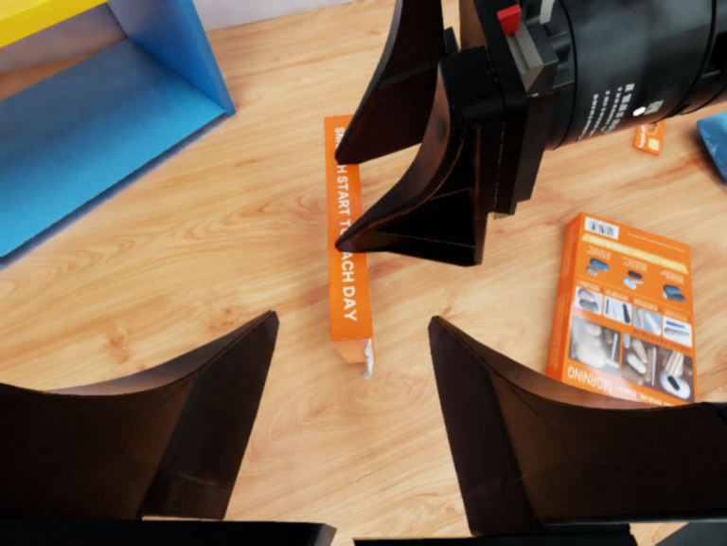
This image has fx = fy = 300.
Of the flat orange packaging at pixel 644,137 and the orange razor box at pixel 354,299, the one farther from the camera is the flat orange packaging.
The distance from the orange razor box at pixel 354,299 to the flat orange packaging at pixel 644,137 is 17.1 in.
Of the point at 82,311 and the point at 332,246, the shallower in depth is the point at 332,246.
The nearer to the camera, of the point at 287,253 and the point at 182,415, is the point at 182,415.
